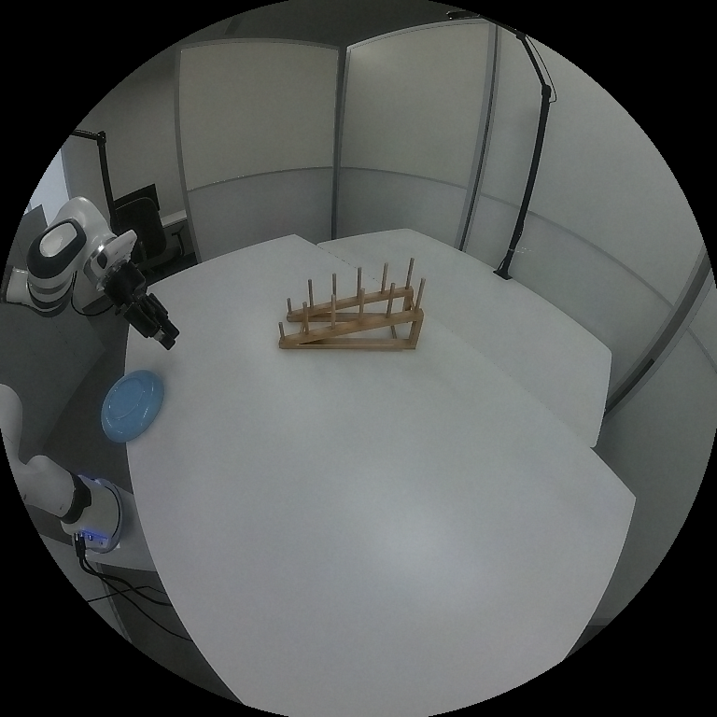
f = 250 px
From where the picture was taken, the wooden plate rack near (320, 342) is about 55 cm away.
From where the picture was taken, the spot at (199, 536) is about 26 cm away.
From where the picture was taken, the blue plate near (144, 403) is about 38 cm away.
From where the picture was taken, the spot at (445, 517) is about 31 cm away.
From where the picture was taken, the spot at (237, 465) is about 35 cm away.
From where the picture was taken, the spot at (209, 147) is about 86 cm away.
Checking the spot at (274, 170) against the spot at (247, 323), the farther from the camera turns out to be the spot at (274, 170).
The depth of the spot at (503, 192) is 78 cm.
